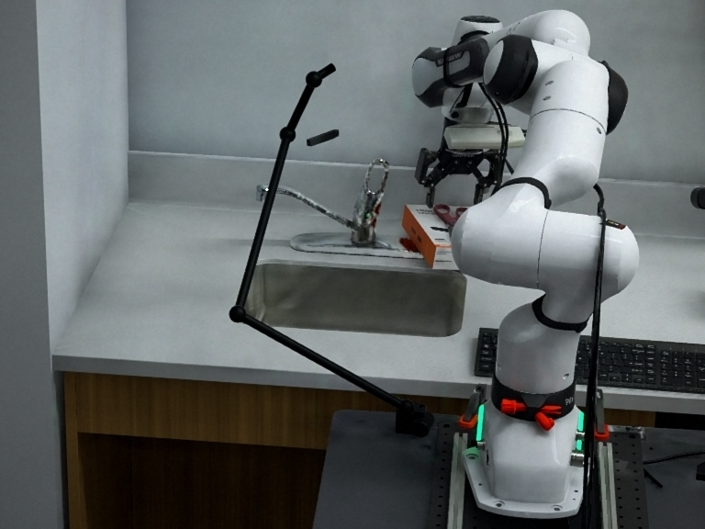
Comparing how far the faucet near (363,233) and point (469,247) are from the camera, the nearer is point (469,247).
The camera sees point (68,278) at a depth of 3.33 m.
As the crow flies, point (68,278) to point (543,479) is 0.92 m.
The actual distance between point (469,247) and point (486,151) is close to 0.81 m.
